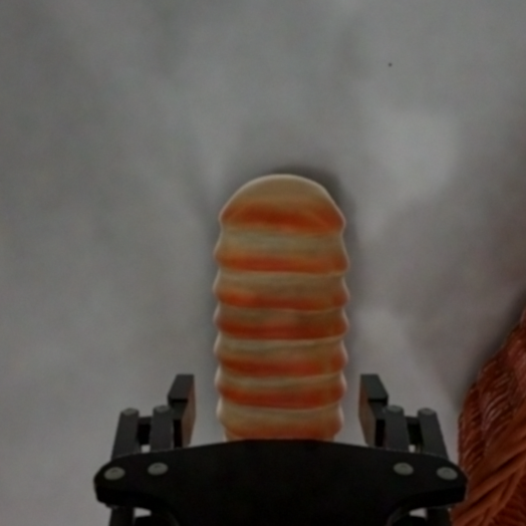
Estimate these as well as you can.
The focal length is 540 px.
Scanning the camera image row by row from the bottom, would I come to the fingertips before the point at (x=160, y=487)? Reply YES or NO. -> NO
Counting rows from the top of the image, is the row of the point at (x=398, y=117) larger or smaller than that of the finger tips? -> smaller
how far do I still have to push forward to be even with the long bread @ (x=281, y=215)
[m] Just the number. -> 0.048
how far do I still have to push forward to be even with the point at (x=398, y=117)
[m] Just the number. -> 0.091
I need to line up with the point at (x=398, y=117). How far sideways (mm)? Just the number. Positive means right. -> +58
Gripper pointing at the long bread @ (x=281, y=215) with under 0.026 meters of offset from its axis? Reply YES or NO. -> NO
